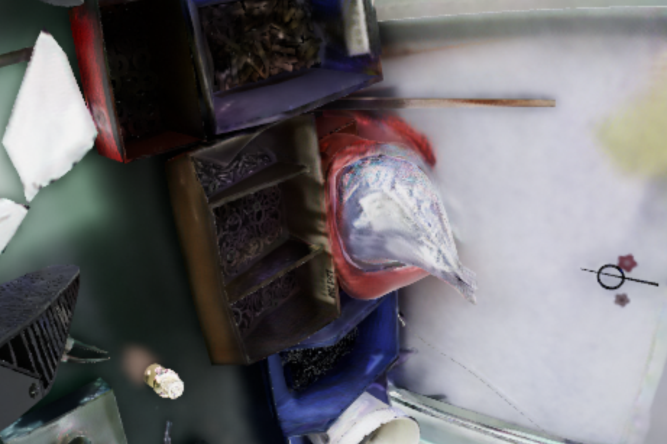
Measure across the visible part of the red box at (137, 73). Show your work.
Actual size ≈ 8.9 cm
Endpoints: (82, 85), (192, 63)
Apparent size = √((192 − 82)² + (85 − 63)²) = 112 px
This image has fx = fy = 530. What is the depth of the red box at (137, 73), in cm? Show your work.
Distance = focal length × actual size / apparent size = 530 × 8.9 / 112 = 42.1 cm
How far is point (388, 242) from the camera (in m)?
0.519
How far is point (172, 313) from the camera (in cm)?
48.2
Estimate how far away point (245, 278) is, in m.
0.520
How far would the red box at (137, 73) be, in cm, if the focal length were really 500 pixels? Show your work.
Distance = focal length × actual size / apparent size = 500 × 8.9 / 112 = 39.7 cm
